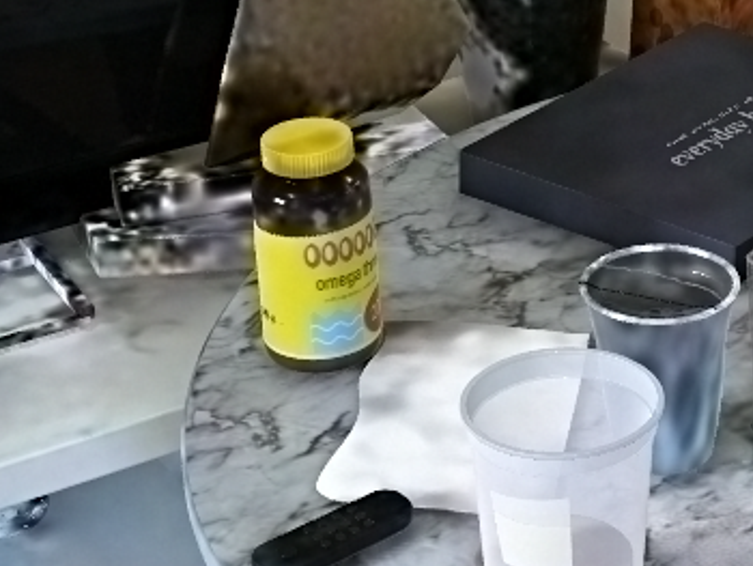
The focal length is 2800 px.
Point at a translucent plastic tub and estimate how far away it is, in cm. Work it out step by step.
Location: (526, 446)
Endpoints: (478, 498), (647, 498)
Span in the image = 647 − 478 = 169 px
Physical span ≈ 9.5 cm
Distance from the camera = focal length × physical span ÷ span in the image = 2800 × 9.5 ÷ 169 = 157.4 cm
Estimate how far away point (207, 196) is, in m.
2.301
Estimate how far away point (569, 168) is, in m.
2.082
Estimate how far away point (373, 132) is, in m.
2.381
